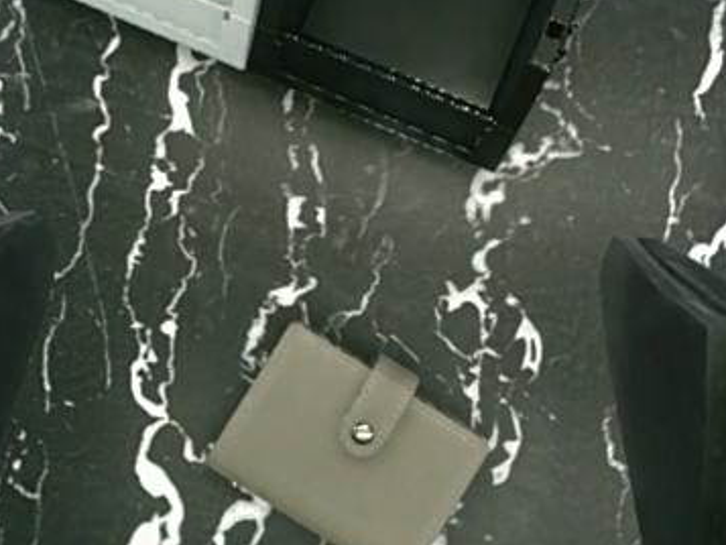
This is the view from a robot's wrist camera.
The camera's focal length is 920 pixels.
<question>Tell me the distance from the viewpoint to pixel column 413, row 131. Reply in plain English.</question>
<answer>I'd say 40 centimetres.</answer>
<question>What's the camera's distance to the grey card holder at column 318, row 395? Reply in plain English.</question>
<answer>The grey card holder at column 318, row 395 sits about 42 centimetres away.</answer>
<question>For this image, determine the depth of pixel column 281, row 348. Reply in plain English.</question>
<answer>Approximately 42 centimetres.</answer>
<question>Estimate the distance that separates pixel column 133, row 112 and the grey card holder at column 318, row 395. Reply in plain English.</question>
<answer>Best guess: 16 centimetres.</answer>
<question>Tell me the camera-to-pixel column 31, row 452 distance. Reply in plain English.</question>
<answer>That's 45 centimetres.</answer>
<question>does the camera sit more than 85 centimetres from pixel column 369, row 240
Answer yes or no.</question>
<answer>No</answer>
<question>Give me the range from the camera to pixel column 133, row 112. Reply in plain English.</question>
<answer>The camera is 44 centimetres from pixel column 133, row 112.</answer>
